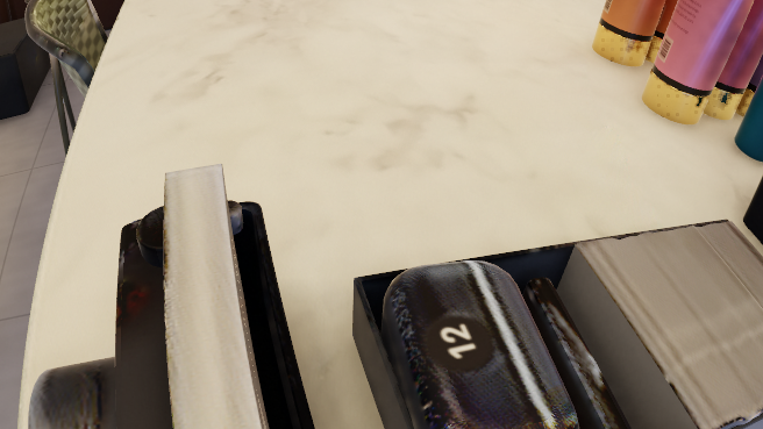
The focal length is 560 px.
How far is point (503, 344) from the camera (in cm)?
15.3
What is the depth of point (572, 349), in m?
0.182
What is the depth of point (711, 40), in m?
0.319
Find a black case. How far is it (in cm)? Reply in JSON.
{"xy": [475, 420], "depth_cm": 13.6}
